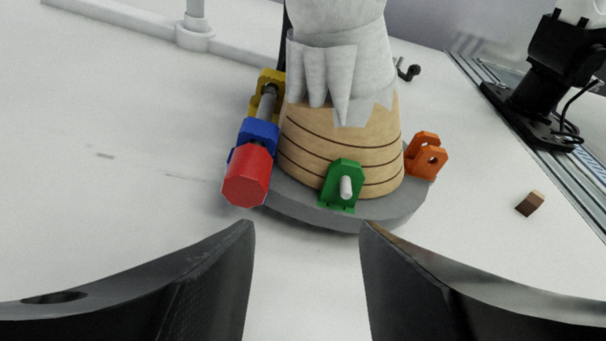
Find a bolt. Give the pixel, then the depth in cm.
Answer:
[255,174], 16.1 cm

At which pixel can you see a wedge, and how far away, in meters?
[527,210], 0.311 meters

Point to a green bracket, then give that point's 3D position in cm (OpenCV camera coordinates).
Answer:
(341, 180), at (2.4, 0.6, 19.0)

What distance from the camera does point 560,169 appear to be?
1.376 ft

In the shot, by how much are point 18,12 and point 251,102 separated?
12.46 inches

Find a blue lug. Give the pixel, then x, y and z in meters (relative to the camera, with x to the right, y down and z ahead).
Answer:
[263, 135], at (-0.024, -0.022, 0.188)

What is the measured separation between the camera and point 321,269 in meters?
0.206

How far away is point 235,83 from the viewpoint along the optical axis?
36.1 cm

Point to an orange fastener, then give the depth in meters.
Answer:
(422,169), 0.243 meters

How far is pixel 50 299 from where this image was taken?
42 millimetres

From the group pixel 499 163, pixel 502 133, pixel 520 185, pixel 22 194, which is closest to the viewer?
pixel 22 194

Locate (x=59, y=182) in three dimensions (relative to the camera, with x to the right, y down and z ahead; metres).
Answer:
(-0.162, 0.008, 0.202)

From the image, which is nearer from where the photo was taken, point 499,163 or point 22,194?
point 22,194

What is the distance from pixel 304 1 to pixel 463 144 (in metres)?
0.318

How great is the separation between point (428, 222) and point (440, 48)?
61.8 centimetres

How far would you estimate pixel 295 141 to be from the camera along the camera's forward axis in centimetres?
19.7

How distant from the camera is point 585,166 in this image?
447 mm

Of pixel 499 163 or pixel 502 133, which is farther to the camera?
pixel 502 133

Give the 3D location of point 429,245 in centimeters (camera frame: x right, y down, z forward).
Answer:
(10.3, 6.1, 24.9)

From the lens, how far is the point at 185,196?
221 millimetres

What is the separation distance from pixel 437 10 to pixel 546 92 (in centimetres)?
33.2

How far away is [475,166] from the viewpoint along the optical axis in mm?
365
